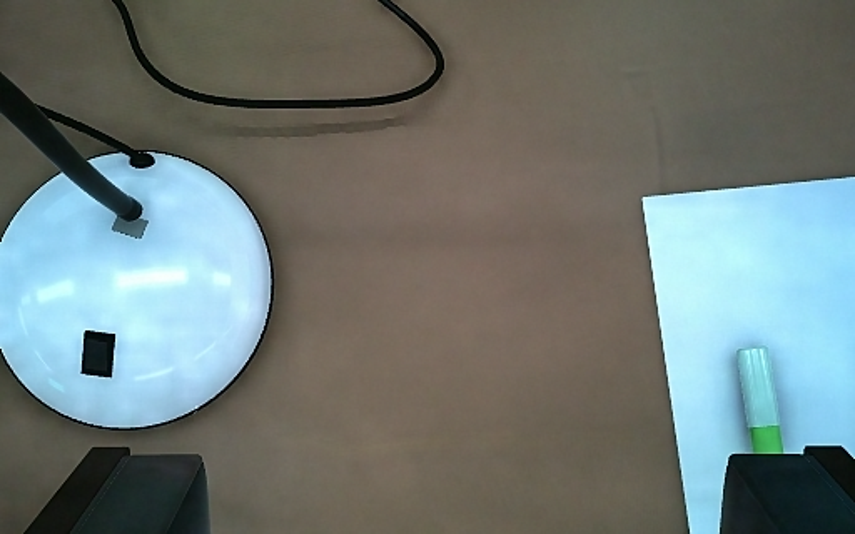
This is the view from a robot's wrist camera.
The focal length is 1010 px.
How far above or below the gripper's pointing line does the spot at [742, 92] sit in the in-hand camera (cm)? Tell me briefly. 3.0 cm up in the tool frame.
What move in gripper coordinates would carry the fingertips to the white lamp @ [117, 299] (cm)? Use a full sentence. It's 15.0 cm left, 6.0 cm down and 32.3 cm forward in the gripper's frame.
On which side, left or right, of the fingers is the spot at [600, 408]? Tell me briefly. right
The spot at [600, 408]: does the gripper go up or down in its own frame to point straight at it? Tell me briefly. Shift down.
